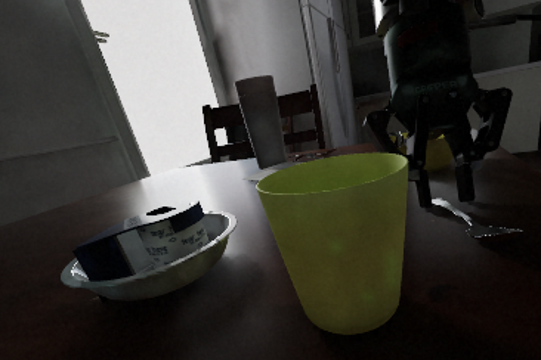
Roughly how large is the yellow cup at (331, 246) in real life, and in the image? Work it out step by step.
Real span: about 10.3 cm
Endpoints: (331, 156), (331, 331)
Span in the image = 331 - 156 = 175 px
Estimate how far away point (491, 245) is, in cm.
20.7
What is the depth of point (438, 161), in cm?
39.5
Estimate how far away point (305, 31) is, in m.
1.844
